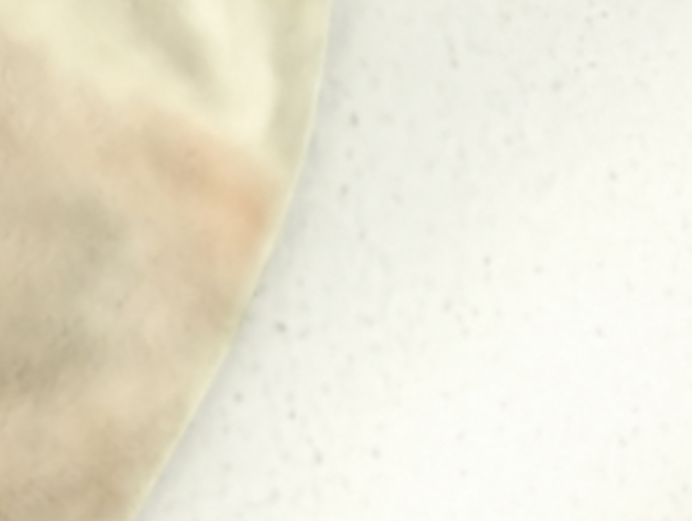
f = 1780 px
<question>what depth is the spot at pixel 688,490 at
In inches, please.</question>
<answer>16.9</answer>
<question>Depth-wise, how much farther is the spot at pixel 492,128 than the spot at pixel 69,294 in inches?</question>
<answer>2.6</answer>
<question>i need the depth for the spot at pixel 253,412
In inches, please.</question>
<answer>14.8</answer>
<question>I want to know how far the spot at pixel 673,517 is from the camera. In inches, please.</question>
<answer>16.7</answer>
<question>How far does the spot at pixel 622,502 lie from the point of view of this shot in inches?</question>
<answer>16.5</answer>
